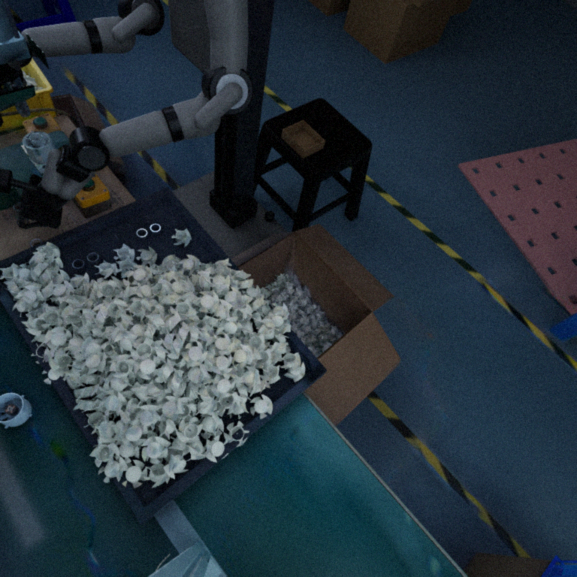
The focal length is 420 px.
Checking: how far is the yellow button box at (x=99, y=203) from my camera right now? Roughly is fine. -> I'd say 1.0 metres.
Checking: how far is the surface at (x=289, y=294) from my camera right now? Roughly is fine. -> Close to 1.7 metres.
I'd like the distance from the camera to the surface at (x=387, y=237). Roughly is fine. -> About 2.0 metres from the camera.
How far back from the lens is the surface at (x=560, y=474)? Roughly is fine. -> 1.6 metres.
